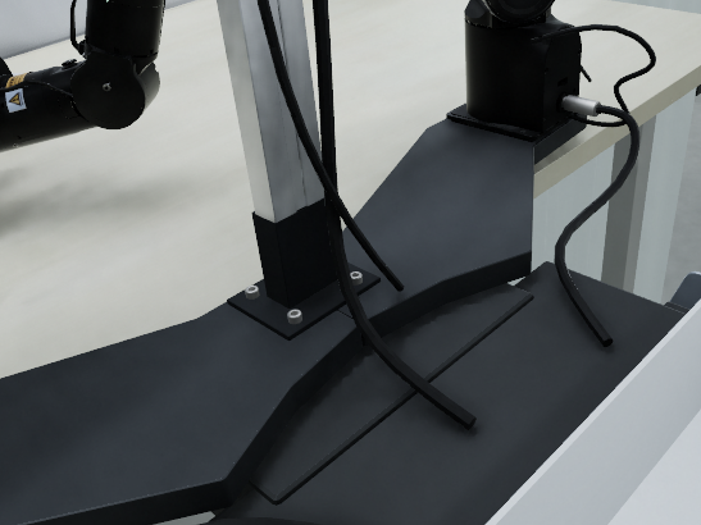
Say whether the spot at column 295, row 341 sits closer to the lens than the spot at column 423, row 514 does. Answer yes or no.
no
what depth is the spot at column 33, row 260 at
61.0 centimetres
Is the spot at column 547, row 306 nearer to the camera than the spot at column 522, row 1, or the other way round?
the spot at column 547, row 306
Range to the spot at column 537, row 483?
30.6 centimetres
If you stretched a string from the spot at column 522, row 1 straight to the spot at column 537, row 483, how long would it be?
40.1 centimetres
distance from camera to the spot at column 54, row 336?
52.5 centimetres
How far is it from the spot at column 423, row 514 over to the spot at column 547, row 306?
17.5 centimetres
